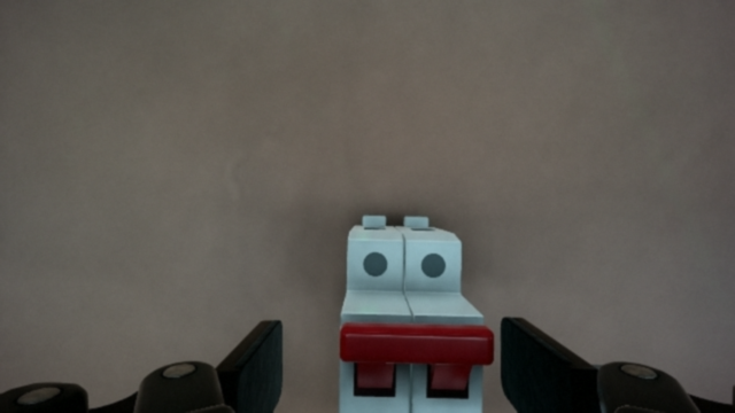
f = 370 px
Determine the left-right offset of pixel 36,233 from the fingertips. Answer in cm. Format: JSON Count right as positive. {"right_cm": -15.5}
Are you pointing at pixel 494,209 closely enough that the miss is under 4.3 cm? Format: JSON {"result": false}
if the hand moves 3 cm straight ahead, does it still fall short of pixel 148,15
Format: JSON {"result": true}
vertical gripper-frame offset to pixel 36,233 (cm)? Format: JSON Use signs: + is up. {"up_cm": 3.1}
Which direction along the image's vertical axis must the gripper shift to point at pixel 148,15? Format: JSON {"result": "up"}
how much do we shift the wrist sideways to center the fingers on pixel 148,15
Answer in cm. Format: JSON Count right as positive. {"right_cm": -10.5}
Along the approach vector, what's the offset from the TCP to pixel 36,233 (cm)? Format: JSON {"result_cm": 5.1}
